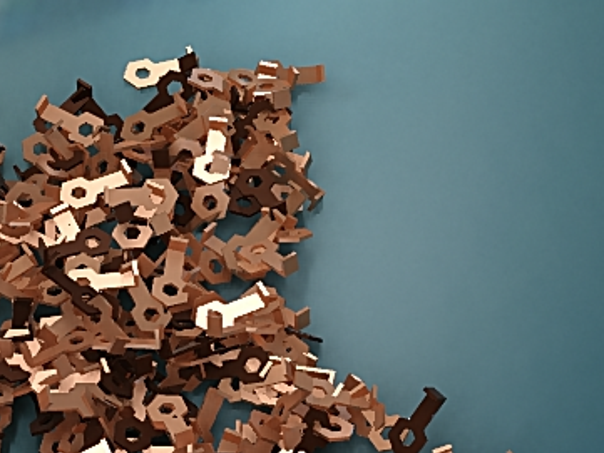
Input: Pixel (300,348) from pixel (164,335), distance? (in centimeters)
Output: around 1.9 cm
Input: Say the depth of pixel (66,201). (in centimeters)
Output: around 57.4 cm
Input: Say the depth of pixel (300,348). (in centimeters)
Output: around 56.3 cm
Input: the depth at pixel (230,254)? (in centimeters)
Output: around 57.1 cm
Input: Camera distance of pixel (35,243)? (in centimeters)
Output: around 57.3 cm
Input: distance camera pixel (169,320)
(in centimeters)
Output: around 56.4 cm
